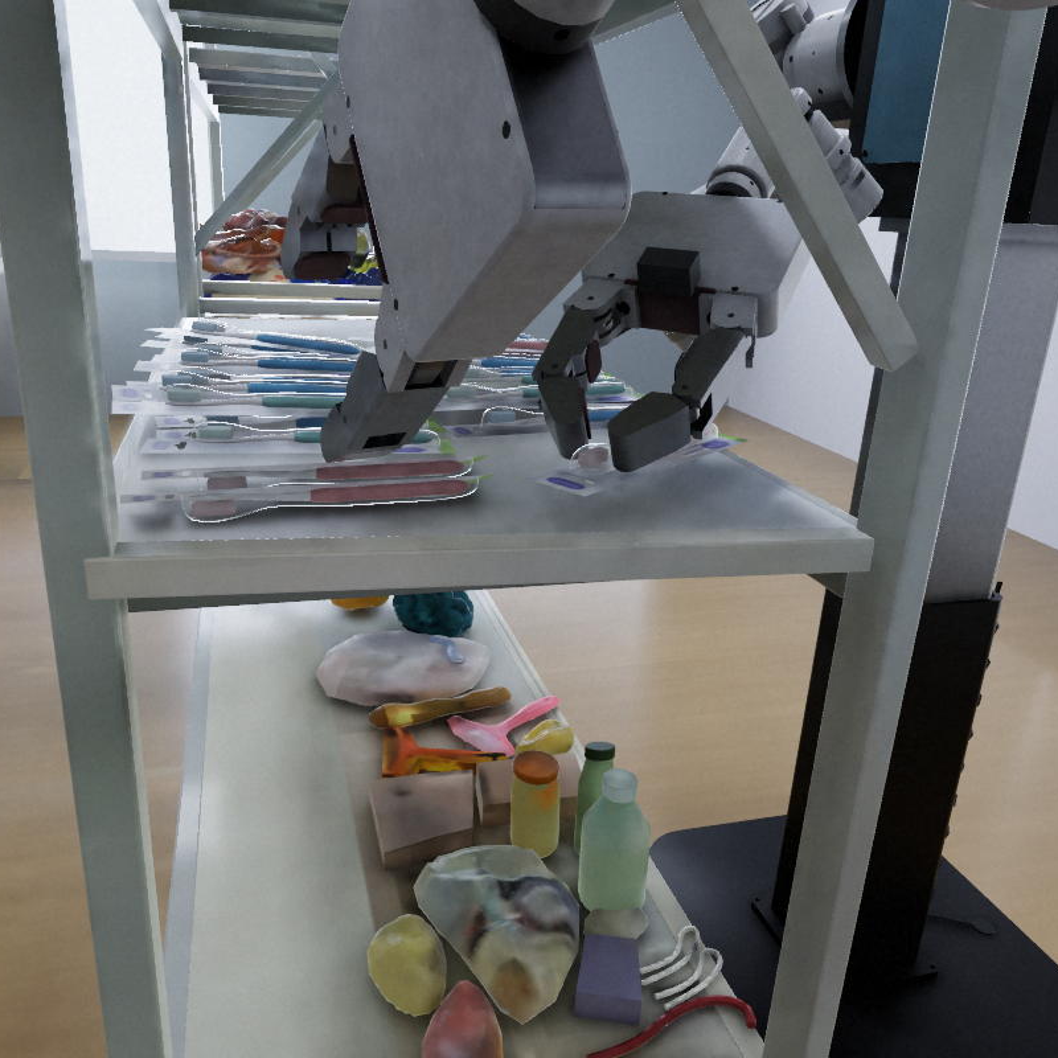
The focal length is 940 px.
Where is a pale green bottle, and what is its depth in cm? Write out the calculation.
Location: (605, 866)
Edges: (580, 851), (649, 856)
Span in pixels = √((649 − 580)² + (856 − 851)²) = 69 px
Real span ≈ 6.6 cm
Distance = focal length × real span ÷ span in pixels = 940 × 6.6 ÷ 69 = 89.9 cm
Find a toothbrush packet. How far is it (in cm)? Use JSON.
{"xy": [525, 422], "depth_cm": 85.0}
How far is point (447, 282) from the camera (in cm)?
34.4
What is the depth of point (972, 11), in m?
0.491
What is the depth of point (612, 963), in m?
0.836
